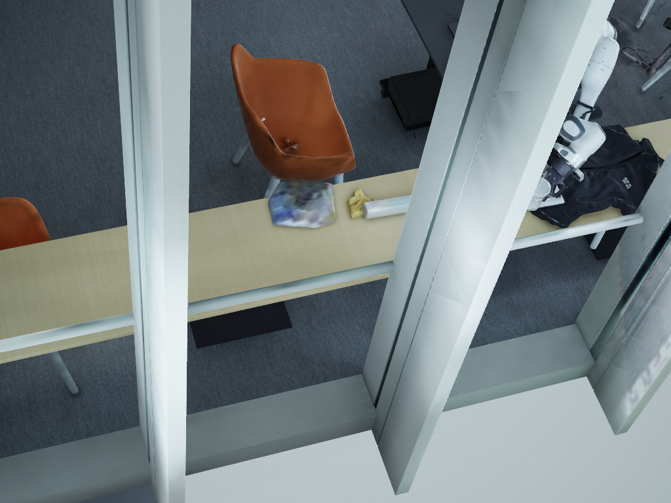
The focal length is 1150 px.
Distance of the plastic bag near (x=297, y=205) relative to the spot at (x=232, y=60)?
a. 2.74 meters
b. 1.79 meters
c. 1.18 meters
d. 0.77 meters
d

depth of the chair near (x=303, y=132)
a. 5.16 meters
b. 19.75 meters
c. 38.66 meters
d. 10.09 meters
a

Could you check if the plastic bag near (x=297, y=205) is closer to the camera than 2 meters?
a. No
b. Yes
a

What's the camera depth reading for the spot at (x=362, y=302)?
a. 8.52 meters
b. 14.21 meters
c. 5.11 meters
d. 23.69 meters
c

